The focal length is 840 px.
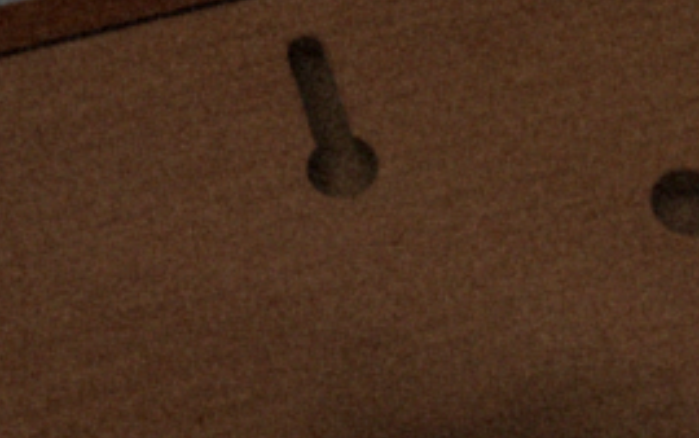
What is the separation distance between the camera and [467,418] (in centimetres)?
10.1

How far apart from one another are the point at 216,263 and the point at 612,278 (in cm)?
5.2

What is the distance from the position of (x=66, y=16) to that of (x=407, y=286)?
0.068 meters

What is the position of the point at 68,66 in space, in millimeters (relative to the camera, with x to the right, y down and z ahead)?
(-40, -22, 133)

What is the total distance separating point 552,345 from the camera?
0.104 metres

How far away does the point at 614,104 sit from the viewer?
0.120 metres

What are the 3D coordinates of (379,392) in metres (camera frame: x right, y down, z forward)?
(0.004, 0.022, 0.103)

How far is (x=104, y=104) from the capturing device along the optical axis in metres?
0.129

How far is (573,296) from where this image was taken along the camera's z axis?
10.7 centimetres

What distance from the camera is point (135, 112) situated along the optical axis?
12.7 centimetres

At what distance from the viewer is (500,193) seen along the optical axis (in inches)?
4.53

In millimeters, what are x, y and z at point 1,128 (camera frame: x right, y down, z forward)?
(-49, -12, 128)

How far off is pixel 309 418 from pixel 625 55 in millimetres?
70

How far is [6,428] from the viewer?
4.20 inches

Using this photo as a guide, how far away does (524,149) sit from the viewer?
0.387ft
